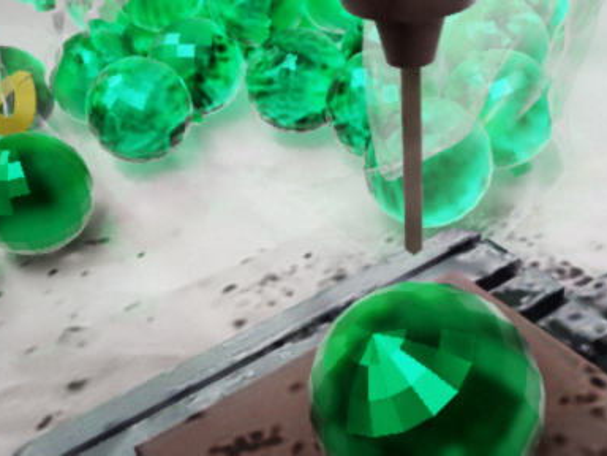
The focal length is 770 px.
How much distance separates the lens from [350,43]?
0.378 meters

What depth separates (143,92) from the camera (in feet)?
1.136

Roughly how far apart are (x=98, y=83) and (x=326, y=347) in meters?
0.232

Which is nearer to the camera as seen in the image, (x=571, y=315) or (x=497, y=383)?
(x=497, y=383)

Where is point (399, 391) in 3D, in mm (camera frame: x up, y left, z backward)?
(-31, -18, -147)

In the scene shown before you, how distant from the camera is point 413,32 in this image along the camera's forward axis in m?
0.115

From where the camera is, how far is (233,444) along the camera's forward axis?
198 mm

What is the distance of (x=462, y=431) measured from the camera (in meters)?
0.146

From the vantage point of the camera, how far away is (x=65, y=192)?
0.304m

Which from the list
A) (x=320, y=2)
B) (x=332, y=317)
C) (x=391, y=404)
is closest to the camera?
(x=391, y=404)

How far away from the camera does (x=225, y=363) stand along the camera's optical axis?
23.8cm

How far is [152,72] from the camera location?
35.2 cm

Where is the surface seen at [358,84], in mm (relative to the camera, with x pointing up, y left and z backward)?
(61, -23, -328)

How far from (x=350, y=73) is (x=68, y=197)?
129mm

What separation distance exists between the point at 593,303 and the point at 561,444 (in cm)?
7.1

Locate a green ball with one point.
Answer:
[141, 116]

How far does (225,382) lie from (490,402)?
0.104m

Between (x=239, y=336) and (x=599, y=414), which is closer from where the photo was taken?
(x=599, y=414)
